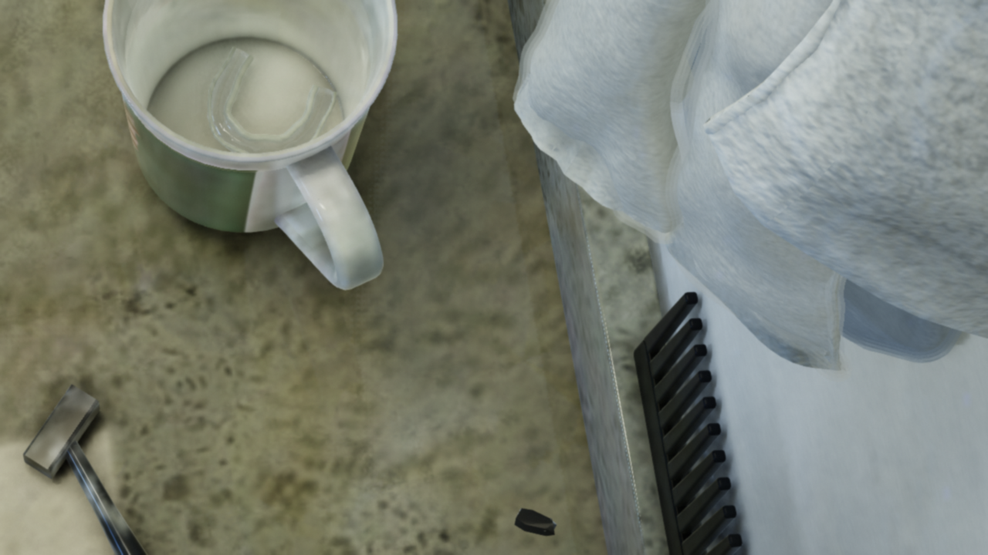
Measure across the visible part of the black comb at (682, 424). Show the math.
True size ~ 7.4 cm
Endpoints: (663, 316), (705, 549)
Apparent size = sqrt((705 - 663)**2 + (549 - 316)**2) = 237 px
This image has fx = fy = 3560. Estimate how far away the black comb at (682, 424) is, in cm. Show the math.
Distance from the camera = focal length * true size / apparent size = 3560 * 7.4 / 237 = 111.2 cm
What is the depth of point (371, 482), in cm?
118.8
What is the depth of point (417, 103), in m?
1.230
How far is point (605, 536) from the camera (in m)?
1.186
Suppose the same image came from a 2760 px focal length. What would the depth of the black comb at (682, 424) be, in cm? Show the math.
Distance from the camera = focal length * true size / apparent size = 2760 * 7.4 / 237 = 86.2 cm
